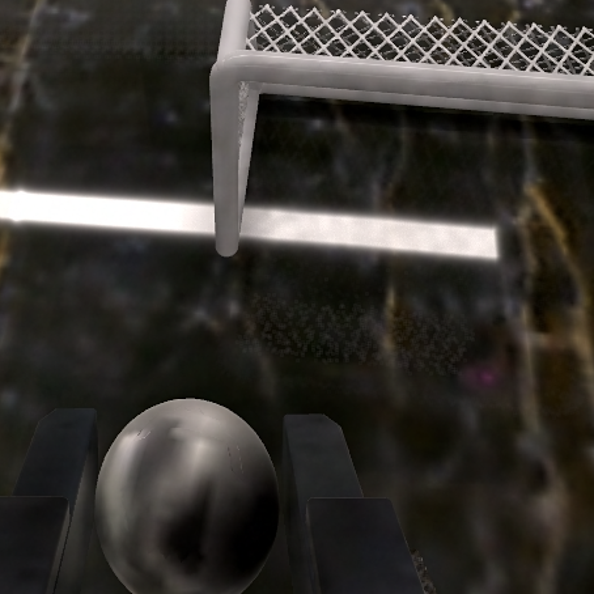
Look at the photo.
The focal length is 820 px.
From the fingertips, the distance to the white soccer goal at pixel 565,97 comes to 4 in.
